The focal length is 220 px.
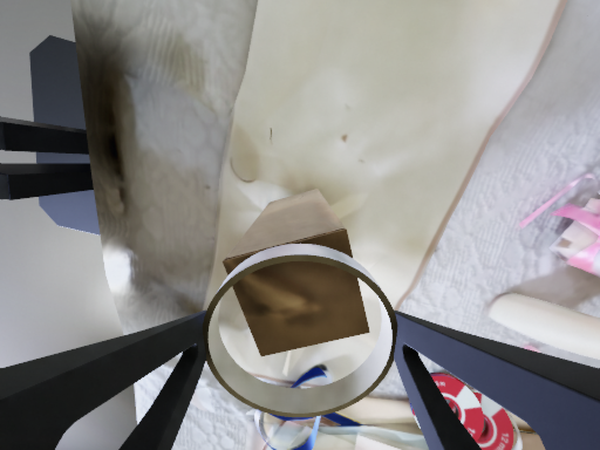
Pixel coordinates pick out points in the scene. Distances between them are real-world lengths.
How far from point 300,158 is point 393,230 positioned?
0.150m

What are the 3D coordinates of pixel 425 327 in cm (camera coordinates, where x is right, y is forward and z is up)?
(4.0, 6.9, -3.2)

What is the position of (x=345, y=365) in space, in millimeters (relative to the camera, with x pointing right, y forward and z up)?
(70, 341, -219)

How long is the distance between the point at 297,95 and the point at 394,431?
1.688 feet

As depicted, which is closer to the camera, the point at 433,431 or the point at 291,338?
the point at 433,431

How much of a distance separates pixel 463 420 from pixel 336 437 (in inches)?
7.84

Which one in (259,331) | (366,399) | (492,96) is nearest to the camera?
(259,331)

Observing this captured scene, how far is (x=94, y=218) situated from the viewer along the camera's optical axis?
0.794 m

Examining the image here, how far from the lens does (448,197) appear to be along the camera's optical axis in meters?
0.272

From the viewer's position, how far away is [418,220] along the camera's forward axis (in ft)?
0.919

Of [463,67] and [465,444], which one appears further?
[463,67]

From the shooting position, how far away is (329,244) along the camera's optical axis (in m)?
0.105

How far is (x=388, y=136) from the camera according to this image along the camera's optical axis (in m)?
0.253

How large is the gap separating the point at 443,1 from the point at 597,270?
33.5 centimetres

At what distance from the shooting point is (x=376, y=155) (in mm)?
259

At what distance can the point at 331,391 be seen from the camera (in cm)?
10.6

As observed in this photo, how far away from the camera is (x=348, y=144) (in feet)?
0.839
